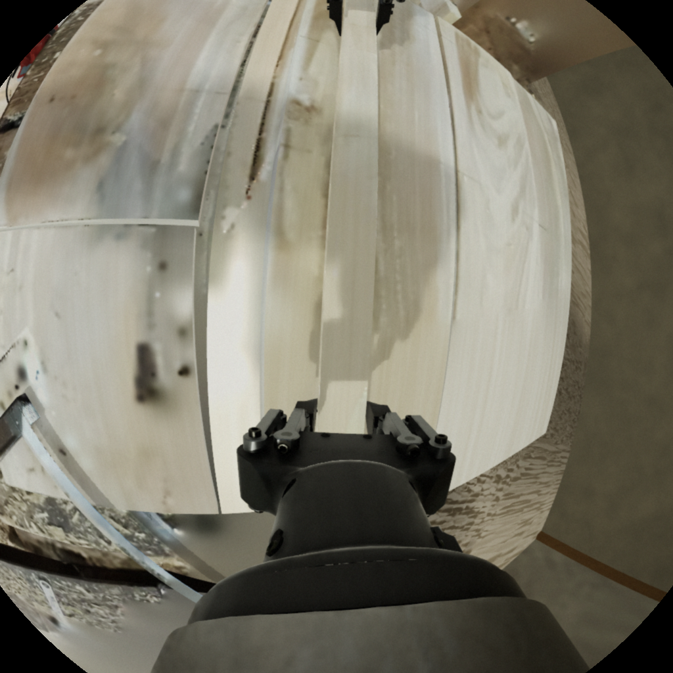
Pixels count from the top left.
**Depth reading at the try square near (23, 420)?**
Approximately 137 millimetres.

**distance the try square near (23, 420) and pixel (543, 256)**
Approximately 724 millimetres.

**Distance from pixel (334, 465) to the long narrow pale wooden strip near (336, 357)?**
Approximately 124 millimetres.

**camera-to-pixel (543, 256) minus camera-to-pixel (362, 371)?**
Approximately 197 millimetres.

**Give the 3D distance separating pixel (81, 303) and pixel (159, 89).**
Approximately 218 millimetres.

